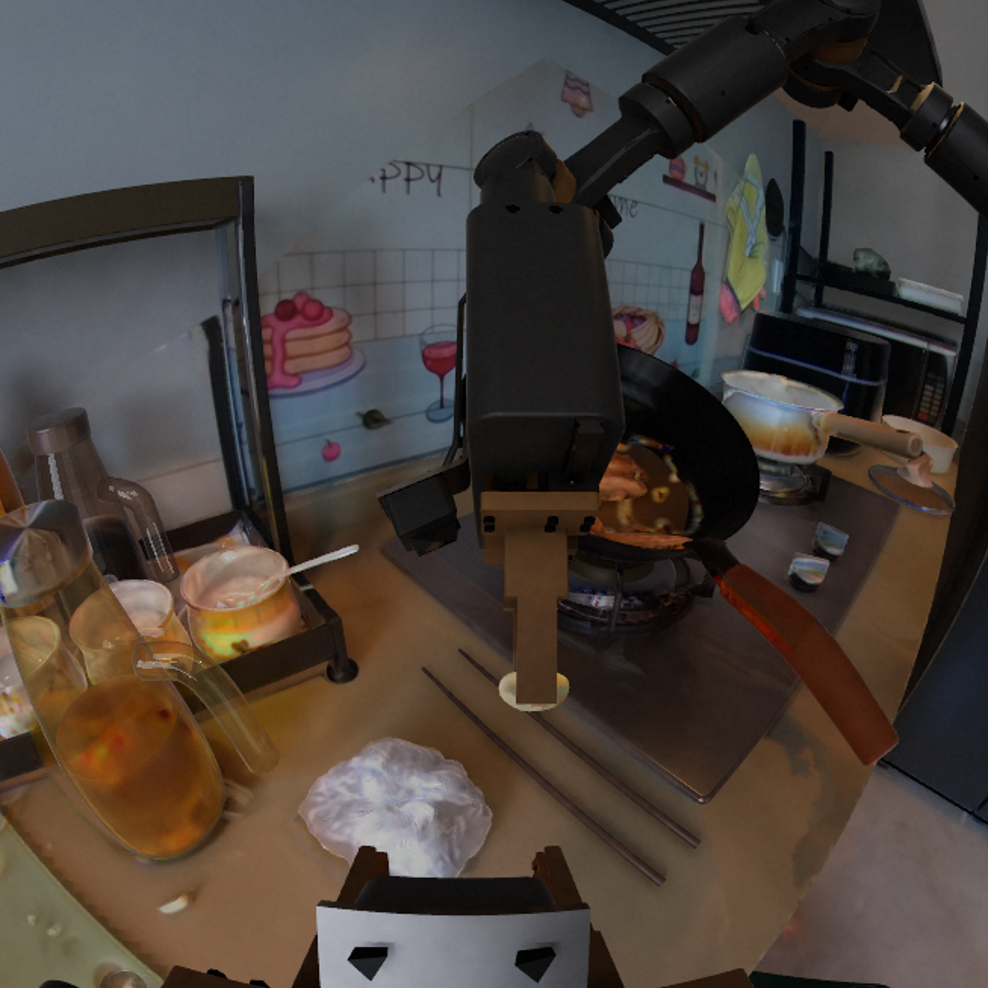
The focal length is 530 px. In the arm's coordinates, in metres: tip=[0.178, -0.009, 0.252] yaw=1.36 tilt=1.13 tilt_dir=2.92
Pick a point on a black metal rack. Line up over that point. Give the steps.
Black metal rack: pixel (177, 215)
Spot straight below the gripper: (458, 984)
Error right in the picture ≈ -0.189 m
Error up in the picture ≈ 0.277 m
Picture right, in the arm's axes = (cos(yaw), sin(yaw)) = (cos(1.36), sin(1.36)) = (0.209, 0.978)
Picture up, in the arm's axes = (-sin(yaw), cos(yaw)) = (-0.978, 0.209)
Move = error right · picture right + error up · picture up = -0.189 · (0.209, 0.978) + 0.277 · (-0.978, 0.209) = (-0.310, -0.127) m
New position = tip + move = (0.178, -0.009) + (-0.310, -0.127) = (-0.132, -0.136) m
Distance to move = √((-0.310)² + (-0.127)²) = 0.335 m
Lined up before the move (within 0.02 m)? 0.335 ≥ 0.02, so no
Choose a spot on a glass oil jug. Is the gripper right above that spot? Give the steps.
Glass oil jug: pixel (115, 742)
Spot straight below the gripper: (458, 984)
Error right in the picture ≈ -0.163 m
Error up in the picture ≈ 0.065 m
Picture right, in the arm's axes = (cos(yaw), sin(yaw)) = (cos(1.36), sin(1.36)) = (0.209, 0.978)
Picture up, in the arm's axes = (-sin(yaw), cos(yaw)) = (-0.978, 0.209)
Move = error right · picture right + error up · picture up = -0.163 · (0.209, 0.978) + 0.065 · (-0.978, 0.209) = (-0.098, -0.146) m
New position = tip + move = (0.178, -0.009) + (-0.098, -0.146) = (0.080, -0.155) m
Distance to move = √((-0.098)² + (-0.146)²) = 0.176 m
Lined up (within 0.02 m)? 0.176 ≥ 0.02, so no
